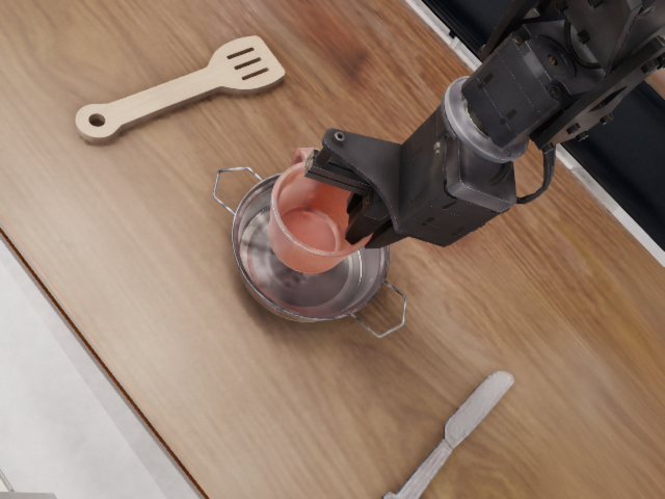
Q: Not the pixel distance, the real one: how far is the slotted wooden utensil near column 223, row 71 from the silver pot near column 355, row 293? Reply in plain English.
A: Straight-line distance, the slotted wooden utensil near column 223, row 71 to the silver pot near column 355, row 293: 7.3 inches.
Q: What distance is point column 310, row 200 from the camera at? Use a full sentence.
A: The estimated depth of point column 310, row 200 from the camera is 12.3 inches.
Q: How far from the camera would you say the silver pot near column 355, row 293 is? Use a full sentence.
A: The camera sees the silver pot near column 355, row 293 at a depth of 13.2 inches.
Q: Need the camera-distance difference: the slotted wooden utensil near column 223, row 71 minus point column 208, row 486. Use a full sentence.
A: The front-to-back separation from point column 208, row 486 back to the slotted wooden utensil near column 223, row 71 is 4.1 inches.
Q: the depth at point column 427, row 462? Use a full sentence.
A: The camera is separated from point column 427, row 462 by 11.9 inches.
